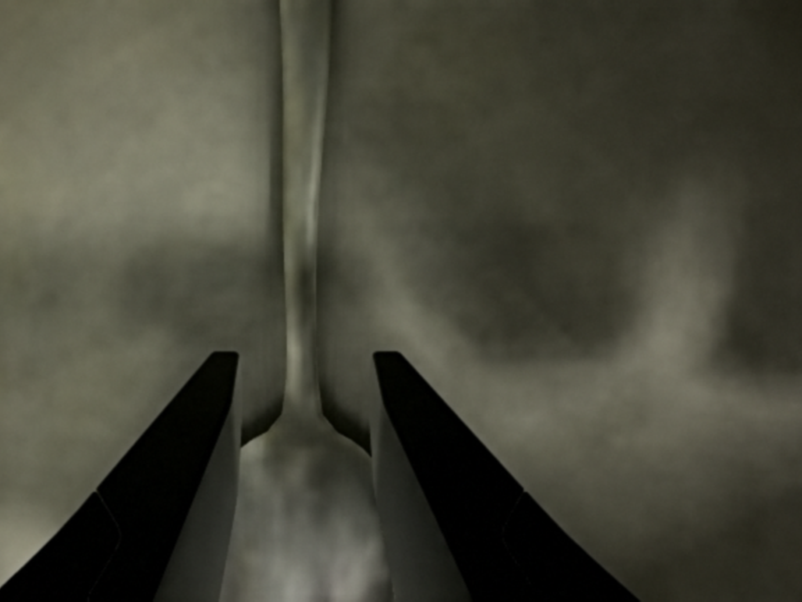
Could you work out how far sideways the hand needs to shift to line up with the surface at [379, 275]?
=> right: 1.4 centimeters
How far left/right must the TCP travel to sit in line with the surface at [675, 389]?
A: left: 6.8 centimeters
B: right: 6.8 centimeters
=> B: right: 6.8 centimeters
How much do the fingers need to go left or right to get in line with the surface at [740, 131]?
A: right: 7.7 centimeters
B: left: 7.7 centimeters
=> A: right: 7.7 centimeters
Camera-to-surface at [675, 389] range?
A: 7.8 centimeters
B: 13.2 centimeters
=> B: 13.2 centimeters
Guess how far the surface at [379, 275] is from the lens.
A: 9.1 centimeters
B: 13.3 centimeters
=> B: 13.3 centimeters
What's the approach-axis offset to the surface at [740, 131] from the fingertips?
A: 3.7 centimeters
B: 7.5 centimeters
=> A: 3.7 centimeters
